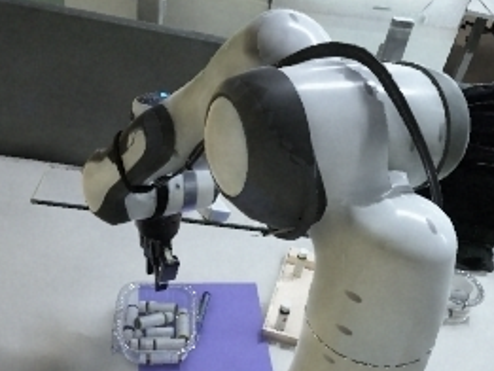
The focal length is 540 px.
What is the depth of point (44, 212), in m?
1.29
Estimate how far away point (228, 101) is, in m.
0.36
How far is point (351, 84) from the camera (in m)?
0.37
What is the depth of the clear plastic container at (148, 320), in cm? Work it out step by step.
Physical span: about 16.5 cm
Opposite edges: (113, 321), (202, 321)
Span in pixels = 202 - 113 = 89 px
Depth = focal length * physical span / span in pixels = 540 * 16.5 / 89 = 100.1 cm
